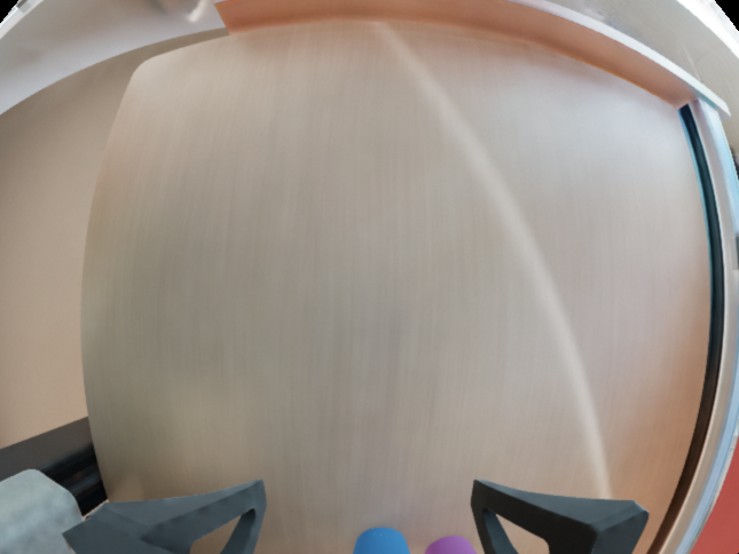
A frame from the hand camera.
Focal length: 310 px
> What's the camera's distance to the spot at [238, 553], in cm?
It's roughly 7.3 cm from the lens.
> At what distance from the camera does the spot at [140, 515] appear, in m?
It's roughly 0.043 m from the lens.
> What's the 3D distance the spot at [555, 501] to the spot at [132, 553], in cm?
roughly 10.5 cm
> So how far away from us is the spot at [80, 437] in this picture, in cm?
Maybe 28.0 cm.
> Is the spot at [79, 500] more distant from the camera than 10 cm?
yep
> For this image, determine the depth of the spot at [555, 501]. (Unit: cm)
The camera is 6.1 cm from the spot at [555, 501].
